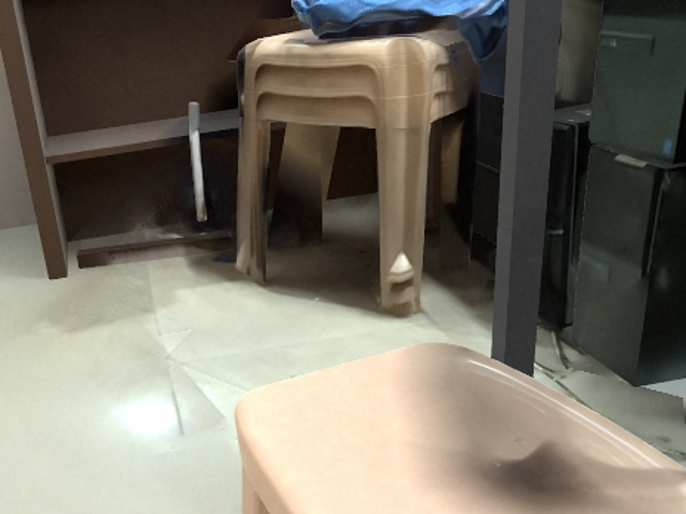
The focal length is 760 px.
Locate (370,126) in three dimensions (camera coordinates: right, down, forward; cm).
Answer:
(4.5, -24.3, 147.4)

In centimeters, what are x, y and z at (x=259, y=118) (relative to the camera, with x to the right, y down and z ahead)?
(-17.5, -28.7, 158.9)

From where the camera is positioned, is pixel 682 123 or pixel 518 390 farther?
pixel 682 123

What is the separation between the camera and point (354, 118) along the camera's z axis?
148.5 centimetres

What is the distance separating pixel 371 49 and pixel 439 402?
2.728 feet

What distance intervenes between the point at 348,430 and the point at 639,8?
2.709ft

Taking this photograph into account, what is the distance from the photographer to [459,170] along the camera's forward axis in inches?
68.11

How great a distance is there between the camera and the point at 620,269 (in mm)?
1331

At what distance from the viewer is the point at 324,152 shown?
6.276 feet

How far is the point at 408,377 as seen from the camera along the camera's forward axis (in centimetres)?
84.4

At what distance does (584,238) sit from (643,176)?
0.181 meters

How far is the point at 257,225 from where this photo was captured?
173.2 centimetres

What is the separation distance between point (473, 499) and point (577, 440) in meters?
0.132

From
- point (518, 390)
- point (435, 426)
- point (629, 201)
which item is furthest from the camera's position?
point (629, 201)

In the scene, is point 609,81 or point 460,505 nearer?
point 460,505

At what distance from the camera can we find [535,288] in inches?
42.06

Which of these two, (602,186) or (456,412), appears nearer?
(456,412)

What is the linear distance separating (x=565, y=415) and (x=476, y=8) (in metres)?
0.918

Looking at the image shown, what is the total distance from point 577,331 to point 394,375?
71.2cm

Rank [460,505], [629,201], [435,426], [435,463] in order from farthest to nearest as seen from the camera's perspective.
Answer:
[629,201], [435,426], [435,463], [460,505]

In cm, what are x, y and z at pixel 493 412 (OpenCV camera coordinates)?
(14.2, 15.3, 77.9)

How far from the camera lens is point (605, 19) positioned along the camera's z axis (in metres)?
1.296

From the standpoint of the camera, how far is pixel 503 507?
2.130ft
